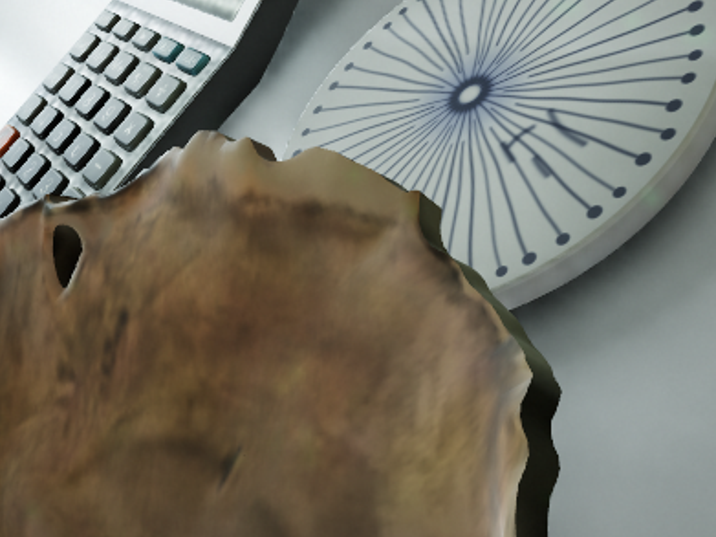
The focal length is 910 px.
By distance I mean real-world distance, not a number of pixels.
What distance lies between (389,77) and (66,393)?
0.102 m

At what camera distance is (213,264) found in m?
0.128

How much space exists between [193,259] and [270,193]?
0.86 inches

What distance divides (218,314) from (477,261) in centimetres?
5.3

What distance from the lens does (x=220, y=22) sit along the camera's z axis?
26.4 centimetres

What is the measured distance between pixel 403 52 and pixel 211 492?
0.125 m

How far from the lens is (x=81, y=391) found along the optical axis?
155 millimetres

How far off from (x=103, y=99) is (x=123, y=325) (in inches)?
6.12

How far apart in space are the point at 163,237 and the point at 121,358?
0.070 feet

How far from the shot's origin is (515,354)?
80 mm

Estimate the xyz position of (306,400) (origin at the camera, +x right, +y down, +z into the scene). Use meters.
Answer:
(-0.006, 0.016, 0.109)

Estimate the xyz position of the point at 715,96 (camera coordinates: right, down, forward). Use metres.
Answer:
(0.060, -0.029, 0.152)

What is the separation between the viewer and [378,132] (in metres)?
0.201

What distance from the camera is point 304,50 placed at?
261 millimetres

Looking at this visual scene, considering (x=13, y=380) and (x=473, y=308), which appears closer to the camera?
(x=473, y=308)

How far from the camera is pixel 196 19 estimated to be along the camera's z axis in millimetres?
276

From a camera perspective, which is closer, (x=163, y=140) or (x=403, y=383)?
(x=403, y=383)

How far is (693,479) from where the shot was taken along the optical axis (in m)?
0.124

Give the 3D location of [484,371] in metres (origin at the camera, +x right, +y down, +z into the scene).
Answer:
(0.012, 0.009, 0.084)

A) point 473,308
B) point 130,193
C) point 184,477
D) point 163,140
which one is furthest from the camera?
point 163,140

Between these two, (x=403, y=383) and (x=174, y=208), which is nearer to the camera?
(x=403, y=383)

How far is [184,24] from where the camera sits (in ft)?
0.921

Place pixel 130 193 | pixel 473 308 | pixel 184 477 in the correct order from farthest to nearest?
pixel 130 193 → pixel 184 477 → pixel 473 308
